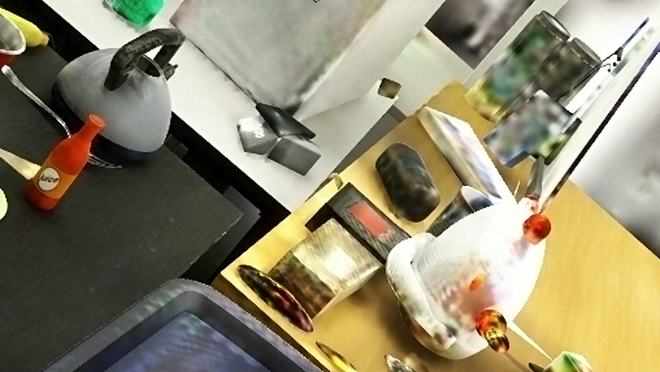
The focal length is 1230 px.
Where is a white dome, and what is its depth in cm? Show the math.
Location: (472, 292)
Endpoints: (401, 316), (541, 262)
Apparent size = √((541 − 401)² + (316 − 262)²) = 150 px
Actual size ≈ 18.2 cm
Depth = focal length × actual size ÷ apparent size = 1230 × 18.2 ÷ 150 = 149.2 cm
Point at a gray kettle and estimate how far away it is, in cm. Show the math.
Location: (108, 76)
Endpoints: (57, 76), (170, 97)
Apparent size = √((170 − 57)² + (97 − 76)²) = 115 px
Actual size ≈ 12.7 cm
Depth = focal length × actual size ÷ apparent size = 1230 × 12.7 ÷ 115 = 135.8 cm
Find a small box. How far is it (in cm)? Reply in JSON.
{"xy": [326, 255], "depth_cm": 142.7}
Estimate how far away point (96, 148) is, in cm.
139.5
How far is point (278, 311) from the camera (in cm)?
134.4
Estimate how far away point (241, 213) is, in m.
1.517
